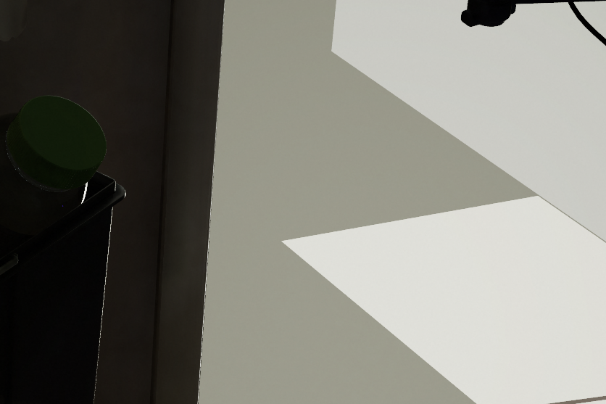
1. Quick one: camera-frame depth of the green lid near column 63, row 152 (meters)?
Close to 1.48 meters.
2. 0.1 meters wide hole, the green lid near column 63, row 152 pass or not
Yes
